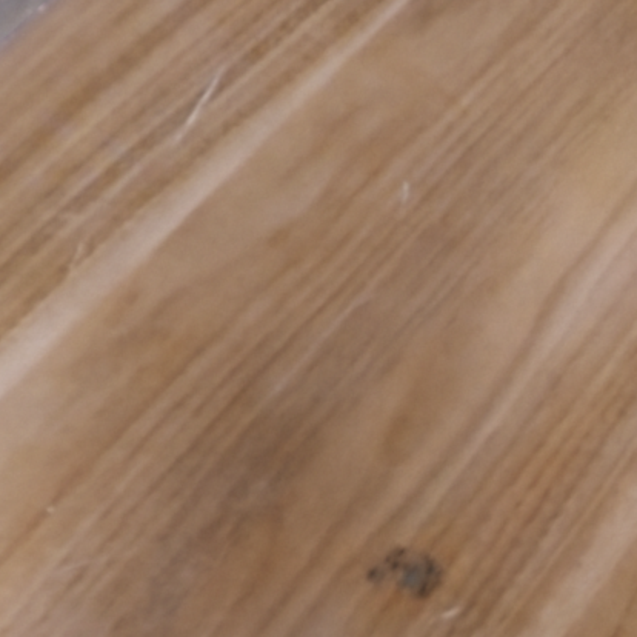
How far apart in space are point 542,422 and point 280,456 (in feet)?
0.277

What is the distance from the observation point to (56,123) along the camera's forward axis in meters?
0.429

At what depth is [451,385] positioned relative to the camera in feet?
1.376

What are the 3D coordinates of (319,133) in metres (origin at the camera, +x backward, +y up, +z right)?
(-0.439, 0.061, 0.001)

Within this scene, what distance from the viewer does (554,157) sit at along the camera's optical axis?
0.447m

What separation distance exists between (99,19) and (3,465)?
148 millimetres

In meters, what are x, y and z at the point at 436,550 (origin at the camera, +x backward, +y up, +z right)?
(-0.404, -0.071, 0.036)

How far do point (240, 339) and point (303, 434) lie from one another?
0.036 meters

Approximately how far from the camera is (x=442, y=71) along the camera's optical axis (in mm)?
451

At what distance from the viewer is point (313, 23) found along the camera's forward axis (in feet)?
1.477

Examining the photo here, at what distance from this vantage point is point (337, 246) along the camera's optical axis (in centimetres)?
42.8

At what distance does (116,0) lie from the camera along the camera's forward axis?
444 mm

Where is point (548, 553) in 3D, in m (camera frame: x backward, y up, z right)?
(-0.407, -0.073, 0.072)

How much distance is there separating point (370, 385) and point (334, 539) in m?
0.049

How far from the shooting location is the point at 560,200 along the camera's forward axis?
443mm

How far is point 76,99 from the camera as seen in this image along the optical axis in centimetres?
43.2
